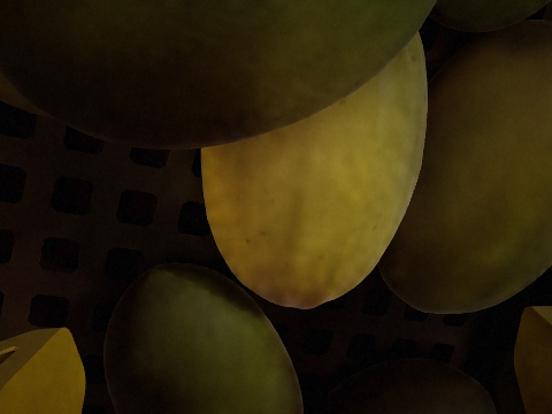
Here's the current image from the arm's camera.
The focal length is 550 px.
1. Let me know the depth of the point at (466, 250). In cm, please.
15.2 cm
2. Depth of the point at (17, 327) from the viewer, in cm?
17.2 cm
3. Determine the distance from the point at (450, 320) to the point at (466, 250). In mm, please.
86 mm
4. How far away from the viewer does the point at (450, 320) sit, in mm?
228 mm
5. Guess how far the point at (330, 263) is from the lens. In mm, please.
135 mm
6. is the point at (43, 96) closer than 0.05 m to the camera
no
